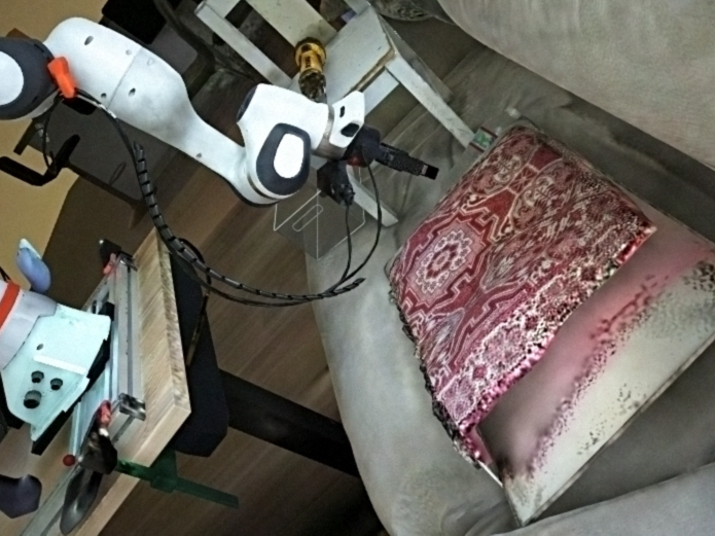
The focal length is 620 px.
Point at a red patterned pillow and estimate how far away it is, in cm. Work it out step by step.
Location: (451, 295)
Opposite edges: (432, 399), (580, 155)
Span in pixels = sqrt((580 - 432)**2 + (399 - 155)**2) = 285 px
True span ~ 39.1 cm
Distance from the camera = focal length * true span / span in pixels = 620 * 39.1 / 285 = 85.1 cm
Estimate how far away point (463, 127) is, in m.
1.180
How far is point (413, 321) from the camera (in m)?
0.924
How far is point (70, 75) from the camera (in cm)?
83.4
